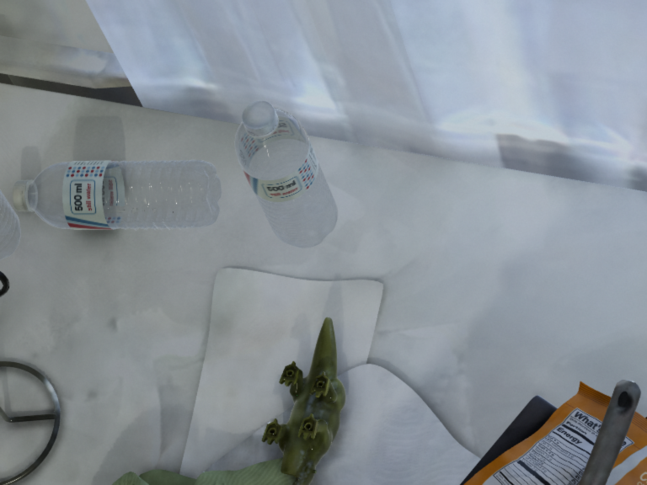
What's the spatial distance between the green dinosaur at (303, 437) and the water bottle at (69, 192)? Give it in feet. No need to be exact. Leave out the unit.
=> 1
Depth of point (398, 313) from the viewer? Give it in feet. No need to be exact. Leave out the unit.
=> 7
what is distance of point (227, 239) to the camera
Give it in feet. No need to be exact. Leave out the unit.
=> 7
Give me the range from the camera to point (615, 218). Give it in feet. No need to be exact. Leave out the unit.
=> 7
